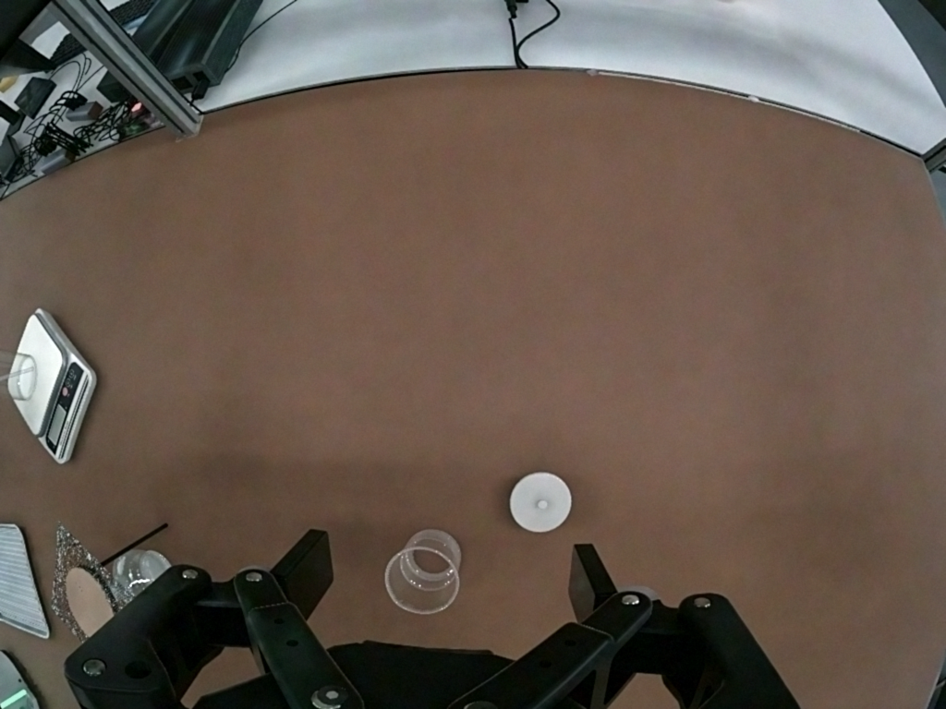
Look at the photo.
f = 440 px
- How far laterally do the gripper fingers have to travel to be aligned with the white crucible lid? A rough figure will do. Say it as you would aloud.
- right six centimetres
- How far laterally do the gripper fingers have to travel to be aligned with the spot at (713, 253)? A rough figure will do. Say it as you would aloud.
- right twenty-six centimetres
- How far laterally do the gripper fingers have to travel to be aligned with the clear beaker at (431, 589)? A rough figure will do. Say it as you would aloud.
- left three centimetres
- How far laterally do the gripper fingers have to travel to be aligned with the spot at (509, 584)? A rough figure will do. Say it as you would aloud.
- right three centimetres
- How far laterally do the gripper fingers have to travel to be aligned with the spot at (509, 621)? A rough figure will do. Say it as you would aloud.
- right four centimetres
